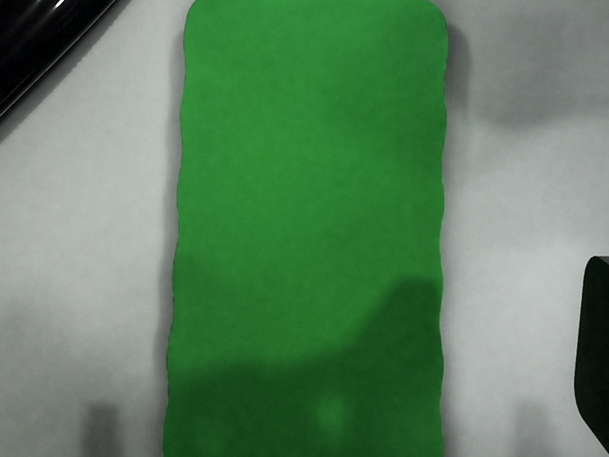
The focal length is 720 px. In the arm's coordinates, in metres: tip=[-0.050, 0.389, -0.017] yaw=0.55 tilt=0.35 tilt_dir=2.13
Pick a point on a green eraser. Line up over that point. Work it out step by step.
Green eraser: pixel (283, 359)
Going straight down, the gripper lands at: (279, 297)
Gap right in the picture ≈ 0.001 m
Gap up in the picture ≈ -0.012 m
Picture right, in the arm's axes = (cos(yaw), sin(yaw)) = (cos(0.55), sin(0.55)) = (0.853, 0.523)
Picture up, in the arm's axes = (-sin(yaw), cos(yaw)) = (-0.523, 0.853)
Move = gap right · picture right + gap up · picture up = 0.001 · (0.853, 0.523) + (-0.012) · (-0.523, 0.853) = (0.007, -0.010) m
New position = tip + move = (-0.050, 0.389) + (0.007, -0.010) = (-0.043, 0.379) m
Length of the move = √(0.007² + (-0.010)²) = 0.012 m
Lined up before the move (within 0.02 m)? 0.012 < 0.02, so yes
